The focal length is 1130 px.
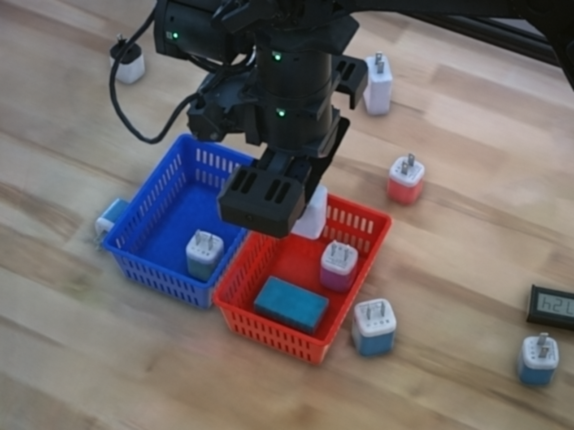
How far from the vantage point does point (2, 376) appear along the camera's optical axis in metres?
0.974

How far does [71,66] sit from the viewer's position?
1.211m

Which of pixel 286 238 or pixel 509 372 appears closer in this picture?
pixel 509 372

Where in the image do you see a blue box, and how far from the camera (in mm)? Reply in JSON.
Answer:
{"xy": [289, 296], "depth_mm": 1007}

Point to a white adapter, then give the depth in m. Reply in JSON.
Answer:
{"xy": [377, 93], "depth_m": 1.144}

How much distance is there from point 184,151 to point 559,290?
37.5 cm

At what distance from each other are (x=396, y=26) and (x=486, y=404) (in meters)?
0.476

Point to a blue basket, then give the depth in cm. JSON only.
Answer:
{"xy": [201, 205], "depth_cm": 109.1}

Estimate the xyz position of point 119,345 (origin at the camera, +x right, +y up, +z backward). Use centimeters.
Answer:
(-14.8, -11.5, -99.5)

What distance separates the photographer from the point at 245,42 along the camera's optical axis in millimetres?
840

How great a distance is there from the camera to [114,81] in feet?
3.047

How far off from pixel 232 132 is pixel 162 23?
0.109 meters

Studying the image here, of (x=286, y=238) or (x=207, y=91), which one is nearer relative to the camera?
(x=207, y=91)

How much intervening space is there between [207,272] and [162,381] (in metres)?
0.110

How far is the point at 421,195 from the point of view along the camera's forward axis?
1104 millimetres

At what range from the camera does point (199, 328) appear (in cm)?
100.6

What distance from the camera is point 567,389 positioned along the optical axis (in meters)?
0.971

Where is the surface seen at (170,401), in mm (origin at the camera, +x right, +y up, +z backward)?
(-99, -159, -960)

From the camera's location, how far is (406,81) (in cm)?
120.1

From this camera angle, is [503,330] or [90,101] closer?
[503,330]
